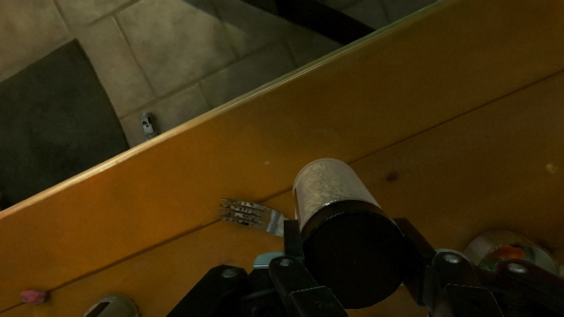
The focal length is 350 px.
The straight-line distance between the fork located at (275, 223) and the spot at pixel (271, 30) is 94.5 centimeters.
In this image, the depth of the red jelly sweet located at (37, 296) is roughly 33.1 centimeters.
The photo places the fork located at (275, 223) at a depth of 30.4 centimeters.
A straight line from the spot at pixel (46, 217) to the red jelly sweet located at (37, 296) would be 7.6 centimeters long.
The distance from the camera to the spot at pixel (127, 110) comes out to 121.2 centimeters.
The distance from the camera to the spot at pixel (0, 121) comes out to 124.6 centimeters.
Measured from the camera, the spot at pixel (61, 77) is 120.0 centimeters away.
